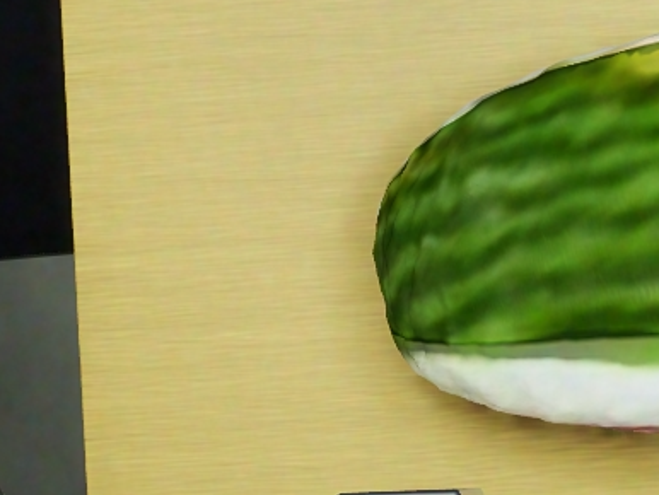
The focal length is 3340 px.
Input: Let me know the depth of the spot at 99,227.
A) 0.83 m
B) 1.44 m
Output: B
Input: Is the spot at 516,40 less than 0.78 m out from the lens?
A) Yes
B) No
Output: B
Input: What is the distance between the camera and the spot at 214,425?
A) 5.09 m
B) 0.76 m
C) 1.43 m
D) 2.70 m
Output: C
